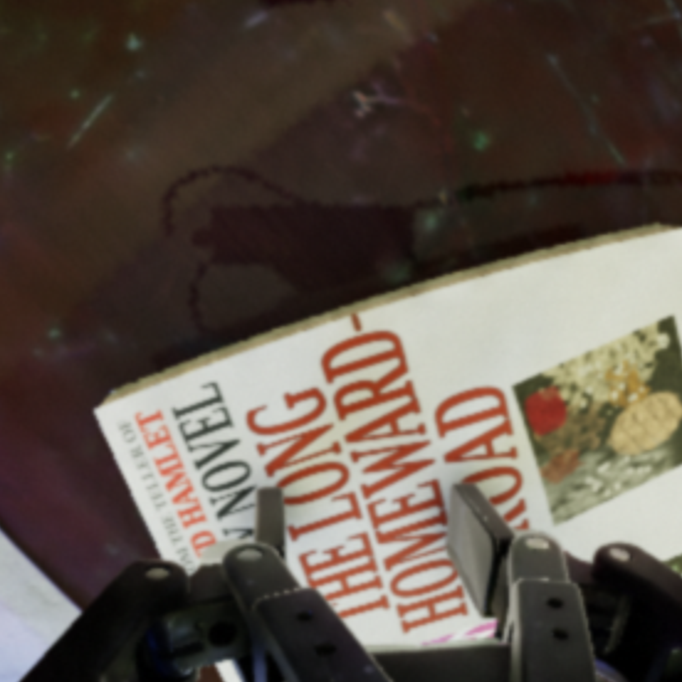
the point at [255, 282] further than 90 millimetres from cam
yes
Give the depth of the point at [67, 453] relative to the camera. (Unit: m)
The point at [67, 453] sits about 0.201 metres away.
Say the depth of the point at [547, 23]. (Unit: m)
It's about 0.192 metres away.
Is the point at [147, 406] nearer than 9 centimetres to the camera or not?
no
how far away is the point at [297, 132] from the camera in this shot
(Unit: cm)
19.2 centimetres.
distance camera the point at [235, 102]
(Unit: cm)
The point at [235, 102] sits about 18.9 centimetres away.
